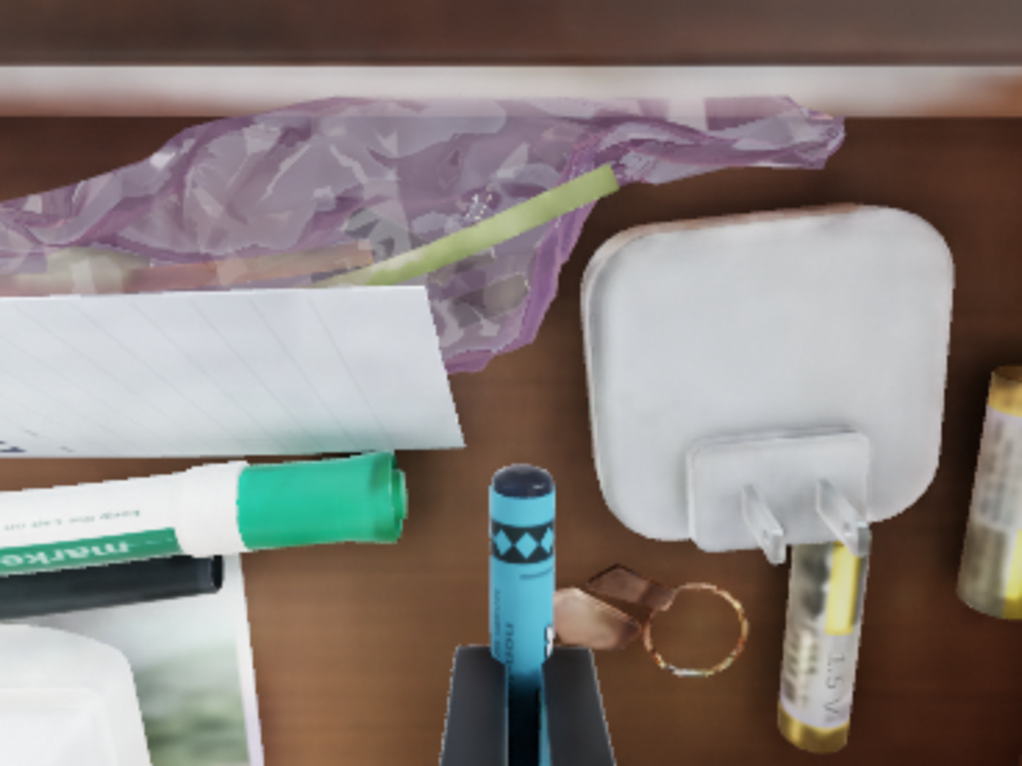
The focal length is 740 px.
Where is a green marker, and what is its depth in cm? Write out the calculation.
Location: (123, 517)
Edge pixels: (17, 491), (24, 574)
Size in the image = sqrt((24 - 17)**2 + (574 - 491)**2) = 83 px
Physical size ~ 1.5 cm
Depth = focal length * physical size / size in the image = 740 * 1.5 / 83 = 13.4 cm
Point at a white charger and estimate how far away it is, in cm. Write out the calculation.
Location: (820, 342)
Edge pixels: (589, 399), (946, 372)
Size in the image = sqrt((946 - 589)**2 + (399 - 372)**2) = 358 px
Physical size ~ 6.1 cm
Depth = focal length * physical size / size in the image = 740 * 6.1 / 358 = 12.6 cm
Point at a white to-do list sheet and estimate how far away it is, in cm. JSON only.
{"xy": [390, 364], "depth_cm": 10.8}
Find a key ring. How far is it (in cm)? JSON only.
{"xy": [645, 595], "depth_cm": 15.8}
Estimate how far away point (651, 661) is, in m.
0.17
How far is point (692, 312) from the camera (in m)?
0.12
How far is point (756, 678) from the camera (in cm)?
16.7
